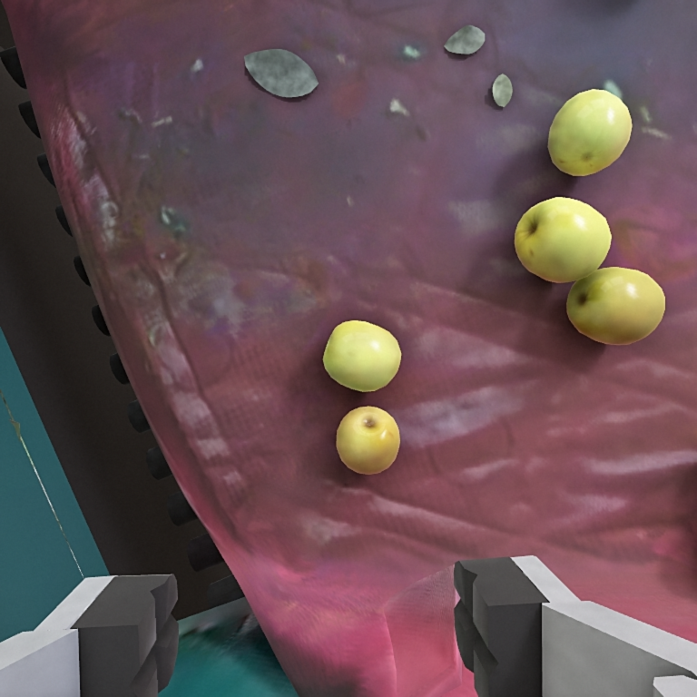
The fruit at (353, 363) has a depth from the camera of 0.186 metres.
Measured from the camera, the leaf at (273, 66) is 0.211 metres away.
The spot at (48, 259) lies at roughly 0.350 metres from the camera.
The image puts the spot at (637, 383) at a depth of 0.218 metres.
The spot at (74, 232) has a depth from the camera of 0.224 metres.
The direct distance between the fruit at (353, 363) and the leaf at (273, 66) works out to 0.145 metres.
